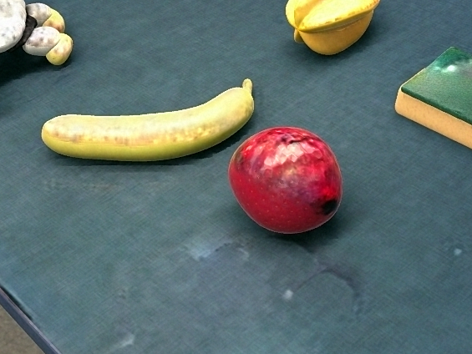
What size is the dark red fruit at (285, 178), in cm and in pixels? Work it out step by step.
Actual size ≈ 7.8 cm
Opposite edges: (262, 131), (311, 229)
Size in pixels = √((311 − 262)² + (229 − 131)²) = 110 px
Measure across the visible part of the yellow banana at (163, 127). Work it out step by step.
Actual size ≈ 17.1 cm
Opposite edges: (52, 149), (253, 110)
Size in pixels = √((253 − 52)² + (149 − 110)²) = 205 px
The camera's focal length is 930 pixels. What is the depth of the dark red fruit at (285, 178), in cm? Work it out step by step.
Depth = focal length × actual size / size in pixels = 930 × 7.8 / 110 = 65.9 cm
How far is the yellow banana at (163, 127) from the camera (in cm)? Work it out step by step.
Depth = focal length × actual size / size in pixels = 930 × 17.1 / 205 = 77.6 cm
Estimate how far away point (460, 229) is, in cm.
66.5
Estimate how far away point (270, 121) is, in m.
0.792
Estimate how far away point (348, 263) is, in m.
0.656
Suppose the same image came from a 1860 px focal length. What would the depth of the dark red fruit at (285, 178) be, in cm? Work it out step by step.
Depth = focal length × actual size / size in pixels = 1860 × 7.8 / 110 = 131.9 cm
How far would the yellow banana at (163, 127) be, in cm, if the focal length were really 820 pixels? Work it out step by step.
Depth = focal length × actual size / size in pixels = 820 × 17.1 / 205 = 68.4 cm
